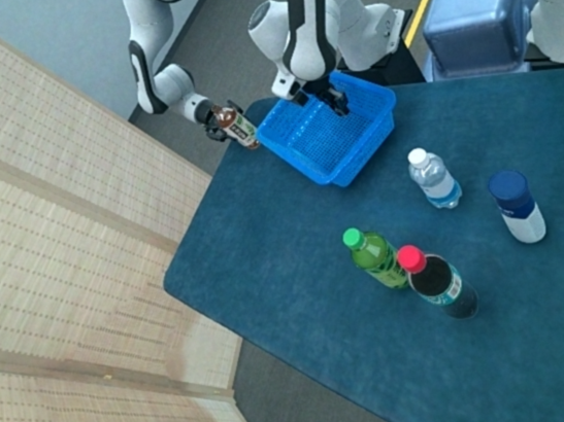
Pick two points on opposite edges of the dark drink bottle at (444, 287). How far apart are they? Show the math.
Real span ≈ 5.8 cm
Endpoints: (430, 302), (458, 273)
Span in pixels = √((458 − 430)² + (302 − 273)²) = 40 px
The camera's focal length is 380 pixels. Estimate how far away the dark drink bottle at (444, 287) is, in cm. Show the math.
Distance = focal length × real span / span in pixels = 380 × 5.8 / 40 = 55.1 cm
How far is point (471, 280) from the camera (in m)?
0.66
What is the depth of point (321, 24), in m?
0.63
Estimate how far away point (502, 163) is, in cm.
72.2
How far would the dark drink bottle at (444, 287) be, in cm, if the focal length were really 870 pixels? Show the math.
Distance = focal length × real span / span in pixels = 870 × 5.8 / 40 = 126.2 cm
